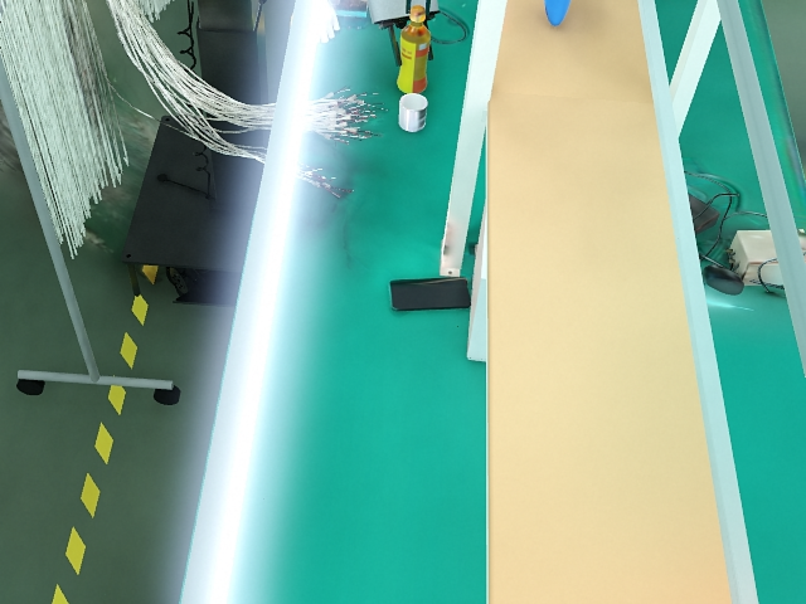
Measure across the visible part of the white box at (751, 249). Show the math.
True size ~ 11.4 cm
Endpoints: (751, 230), (751, 285)
Size in the image = 285 - 230 = 55 px
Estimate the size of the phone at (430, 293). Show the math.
True size ~ 16.1 cm
Endpoints: (389, 295), (469, 292)
Size in the image = sqrt((469 - 389)**2 + (295 - 292)**2) = 80 px
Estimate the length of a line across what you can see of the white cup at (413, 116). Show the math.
True size ~ 8.9 cm
Endpoints: (413, 93), (413, 132)
Size in the image = 132 - 93 = 39 px
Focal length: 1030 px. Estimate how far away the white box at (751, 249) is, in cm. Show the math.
Distance = focal length * true size / size in the image = 1030 * 11.4 / 55 = 213.5 cm
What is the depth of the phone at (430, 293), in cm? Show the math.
Distance = focal length * true size / size in the image = 1030 * 16.1 / 80 = 207.3 cm
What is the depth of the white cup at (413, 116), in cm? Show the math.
Distance = focal length * true size / size in the image = 1030 * 8.9 / 39 = 235.1 cm
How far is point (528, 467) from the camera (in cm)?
132.3
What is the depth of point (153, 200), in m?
2.821
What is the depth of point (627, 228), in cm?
159.6
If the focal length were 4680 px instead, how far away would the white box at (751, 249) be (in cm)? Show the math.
Distance = focal length * true size / size in the image = 4680 * 11.4 / 55 = 970.0 cm
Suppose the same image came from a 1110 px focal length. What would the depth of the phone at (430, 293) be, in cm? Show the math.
Distance = focal length * true size / size in the image = 1110 * 16.1 / 80 = 223.4 cm
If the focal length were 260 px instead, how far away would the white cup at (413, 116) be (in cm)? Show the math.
Distance = focal length * true size / size in the image = 260 * 8.9 / 39 = 59.3 cm
